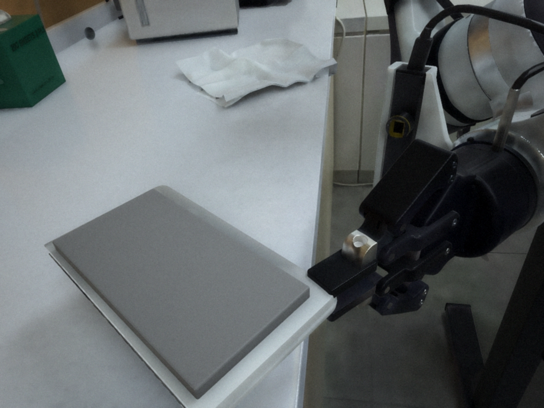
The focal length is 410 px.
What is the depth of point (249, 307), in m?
0.21
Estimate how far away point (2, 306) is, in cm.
32.6
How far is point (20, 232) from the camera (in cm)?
40.2
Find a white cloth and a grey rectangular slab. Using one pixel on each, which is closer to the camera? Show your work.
White cloth: pixel (295, 66), depth ≈ 69.3 cm
Grey rectangular slab: pixel (212, 330), depth ≈ 20.1 cm
Compare the depths: 20.1 < 69.3
Closer: grey rectangular slab
